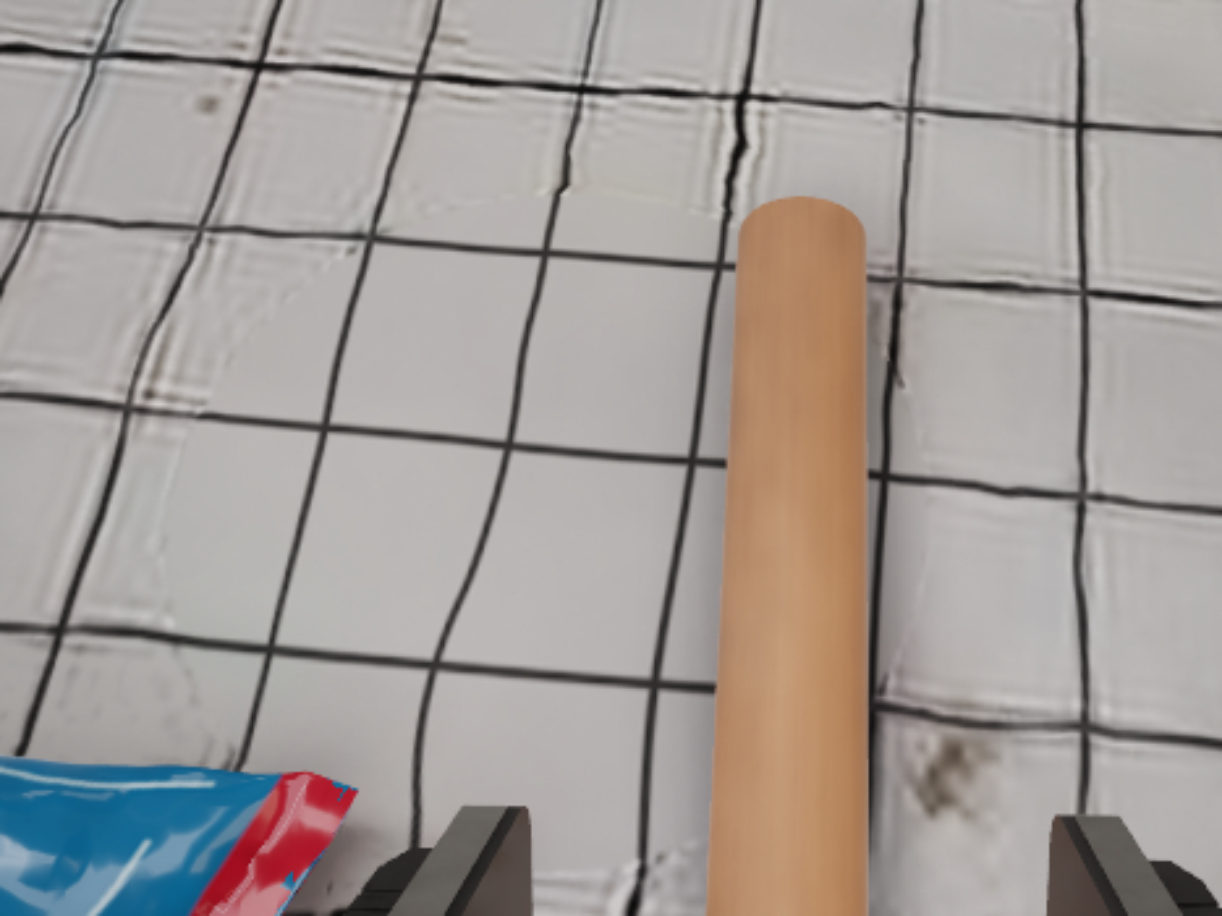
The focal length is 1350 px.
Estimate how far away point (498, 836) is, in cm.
13.9
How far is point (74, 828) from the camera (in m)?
0.21
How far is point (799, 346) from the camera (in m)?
0.25
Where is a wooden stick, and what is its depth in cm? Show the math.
Location: (807, 768)
Endpoints: (719, 638), (868, 638)
Size in the image = 868 − 719 = 149 px
Actual size ≈ 2.6 cm
Depth = focal length × actual size ÷ size in the image = 1350 × 2.6 ÷ 149 = 23.6 cm
